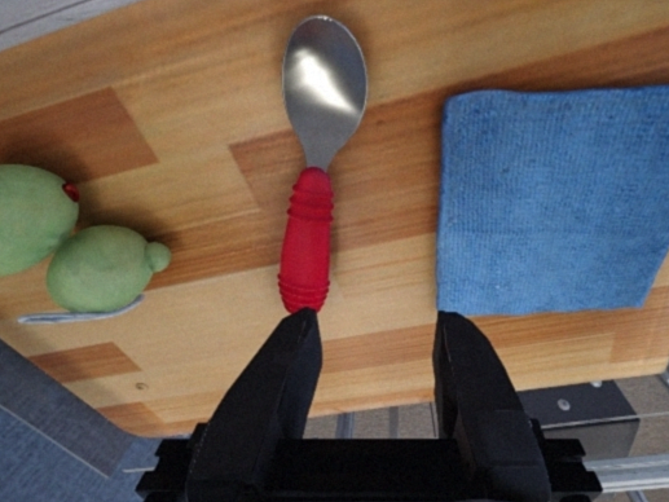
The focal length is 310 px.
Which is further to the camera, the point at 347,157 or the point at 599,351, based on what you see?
the point at 599,351

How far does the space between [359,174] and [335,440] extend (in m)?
0.094

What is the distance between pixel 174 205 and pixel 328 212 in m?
0.072

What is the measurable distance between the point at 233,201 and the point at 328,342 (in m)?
0.097

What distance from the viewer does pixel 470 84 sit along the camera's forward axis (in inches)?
4.02

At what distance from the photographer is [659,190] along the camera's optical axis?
4.05 inches

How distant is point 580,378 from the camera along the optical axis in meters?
0.178

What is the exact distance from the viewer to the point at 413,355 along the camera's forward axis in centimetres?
18.6

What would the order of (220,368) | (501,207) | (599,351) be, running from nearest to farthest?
(501,207), (599,351), (220,368)

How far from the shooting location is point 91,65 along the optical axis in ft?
0.404

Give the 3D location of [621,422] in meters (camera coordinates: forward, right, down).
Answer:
(0.340, 0.362, 0.217)

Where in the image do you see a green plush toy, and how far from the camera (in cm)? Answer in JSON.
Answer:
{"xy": [16, 207], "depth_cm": 13.1}

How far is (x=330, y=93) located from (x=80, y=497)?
34.8 centimetres

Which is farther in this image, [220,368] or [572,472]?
[220,368]

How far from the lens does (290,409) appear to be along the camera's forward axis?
0.083 m

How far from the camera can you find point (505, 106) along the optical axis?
9.9 cm

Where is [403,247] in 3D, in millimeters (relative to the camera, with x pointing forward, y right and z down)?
(145, 34, -2)

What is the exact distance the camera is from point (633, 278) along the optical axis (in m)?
0.126

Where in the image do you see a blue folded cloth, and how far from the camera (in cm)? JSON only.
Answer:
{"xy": [550, 199], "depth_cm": 11.3}

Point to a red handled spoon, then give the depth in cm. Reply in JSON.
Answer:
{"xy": [316, 111], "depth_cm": 11.6}
